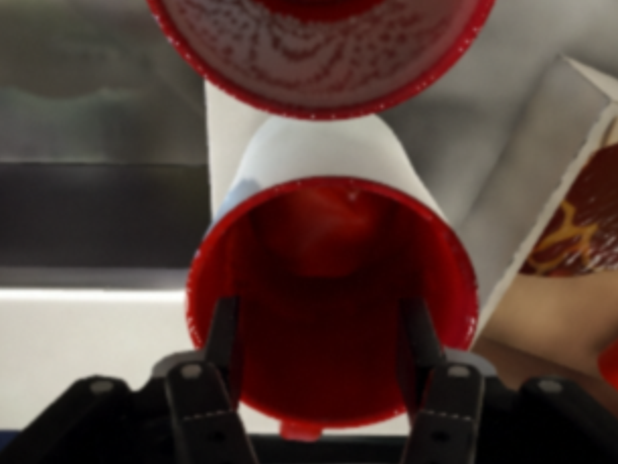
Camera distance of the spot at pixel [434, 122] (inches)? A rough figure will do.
13 inches
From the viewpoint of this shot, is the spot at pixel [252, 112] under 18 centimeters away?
no
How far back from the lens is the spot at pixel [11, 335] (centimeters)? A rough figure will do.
37 centimeters
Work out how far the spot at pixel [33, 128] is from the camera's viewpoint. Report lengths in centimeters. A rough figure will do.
50 centimeters
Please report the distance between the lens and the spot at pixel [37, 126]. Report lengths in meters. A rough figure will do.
0.49 meters
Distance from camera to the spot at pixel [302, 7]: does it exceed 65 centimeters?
no
